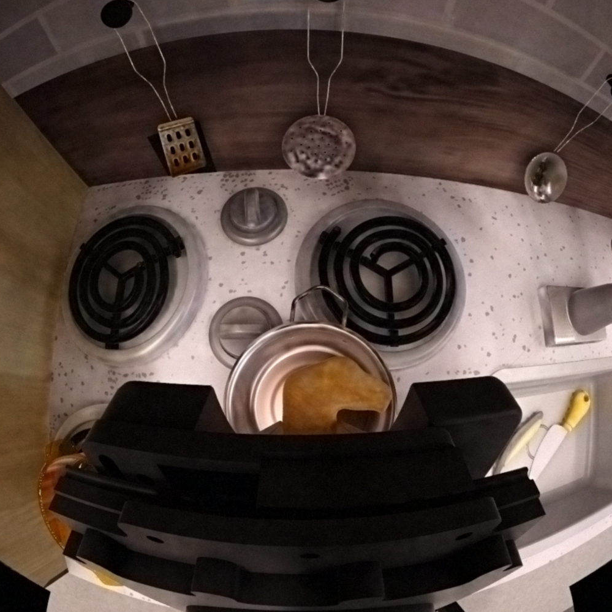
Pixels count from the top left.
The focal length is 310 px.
Of point column 302, row 397 and the silver hanging soup ladle at column 552, row 173, the one with the larger depth is the silver hanging soup ladle at column 552, row 173.
From where the picture was taken, the hanging slotted spatula at column 165, row 130 is about 0.179 m away.
The distance between the lens and the knife at column 547, row 452 is 0.252 m.
